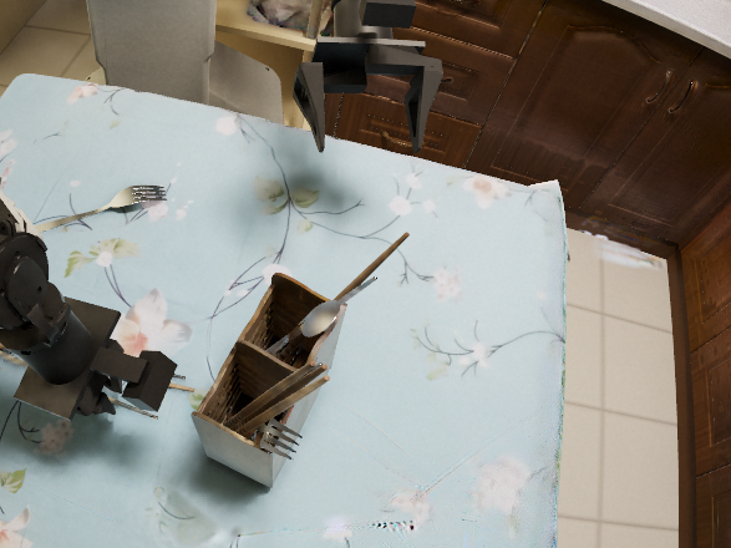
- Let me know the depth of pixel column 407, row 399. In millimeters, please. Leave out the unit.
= 634
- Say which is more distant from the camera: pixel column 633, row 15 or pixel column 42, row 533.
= pixel column 633, row 15
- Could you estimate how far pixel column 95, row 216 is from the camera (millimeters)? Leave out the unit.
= 684
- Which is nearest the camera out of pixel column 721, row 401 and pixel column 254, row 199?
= pixel column 254, row 199
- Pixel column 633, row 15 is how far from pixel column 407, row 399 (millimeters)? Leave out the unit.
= 992
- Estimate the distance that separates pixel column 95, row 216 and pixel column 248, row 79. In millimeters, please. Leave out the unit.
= 721
